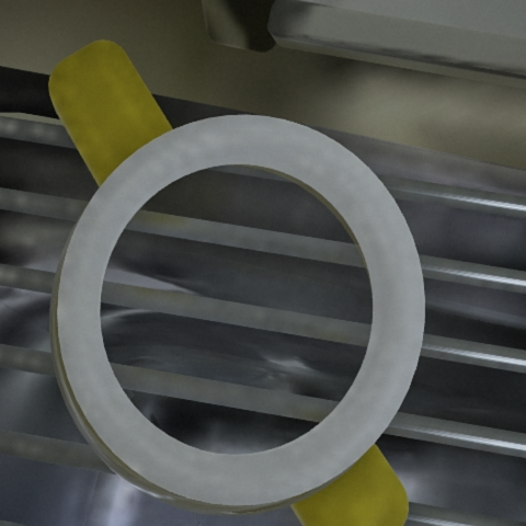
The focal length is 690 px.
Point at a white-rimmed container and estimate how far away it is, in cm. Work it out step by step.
Position in the image: (135, 153)
Opposite edges: (236, 115), (236, 516)
Span in pixels = 516 − 115 = 401 px
Actual span ≈ 7.6 cm
Depth = focal length × actual span ÷ span in pixels = 690 × 7.6 ÷ 401 = 13.1 cm
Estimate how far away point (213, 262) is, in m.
0.19
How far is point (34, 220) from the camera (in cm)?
18.7
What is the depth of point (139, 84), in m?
0.16
